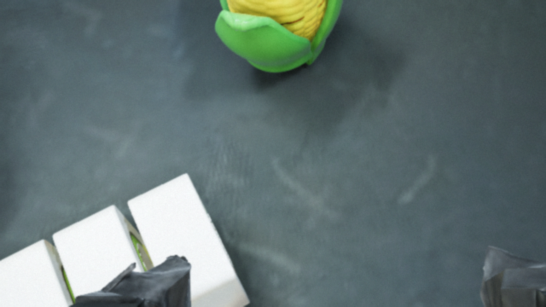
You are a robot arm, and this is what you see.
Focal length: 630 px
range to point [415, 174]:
23.0 centimetres
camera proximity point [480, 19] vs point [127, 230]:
point [127, 230]
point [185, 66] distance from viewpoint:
25.8 centimetres
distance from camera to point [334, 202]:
22.8 centimetres
